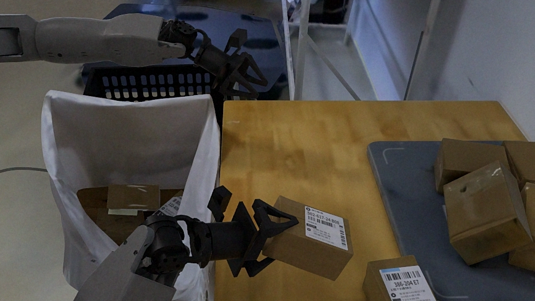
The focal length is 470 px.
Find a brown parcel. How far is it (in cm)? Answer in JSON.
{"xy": [326, 233], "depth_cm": 76.5}
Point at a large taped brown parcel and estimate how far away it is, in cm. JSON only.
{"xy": [488, 228], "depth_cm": 87.1}
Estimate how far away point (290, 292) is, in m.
0.895
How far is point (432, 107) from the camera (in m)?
1.400
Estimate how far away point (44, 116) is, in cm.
118.2
